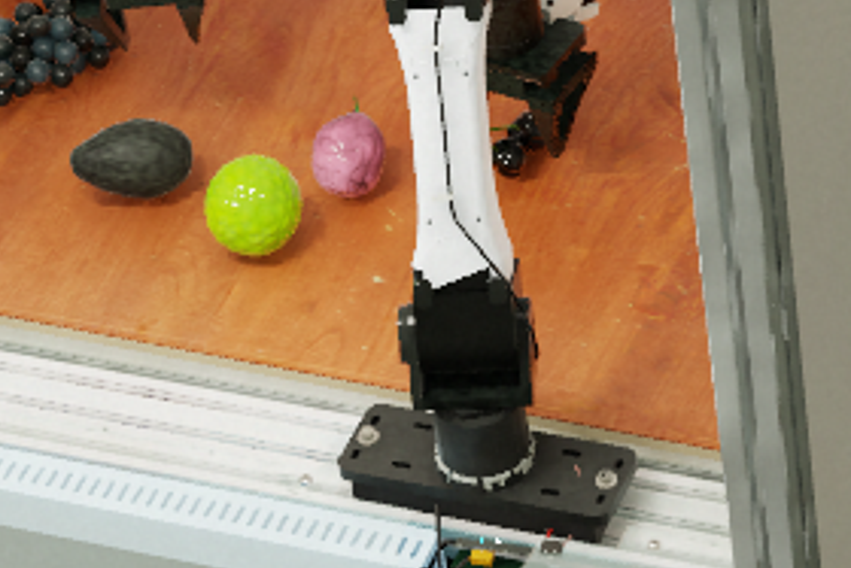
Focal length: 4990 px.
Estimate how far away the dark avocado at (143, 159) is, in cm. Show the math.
Real span ≈ 9.1 cm
Edges: (70, 159), (193, 159)
Apparent span = 193 - 70 = 123 px
Distance from the camera = focal length * real span / apparent span = 4990 * 9.1 / 123 = 369.2 cm
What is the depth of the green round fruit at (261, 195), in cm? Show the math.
Real span ≈ 7.1 cm
Edges: (218, 239), (288, 170)
Apparent span = sqrt((288 - 218)^2 + (239 - 170)^2) = 98 px
Distance from the camera = focal length * real span / apparent span = 4990 * 7.1 / 98 = 361.5 cm
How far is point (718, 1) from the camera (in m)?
2.64
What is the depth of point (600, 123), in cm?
368.2
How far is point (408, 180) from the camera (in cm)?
367.0
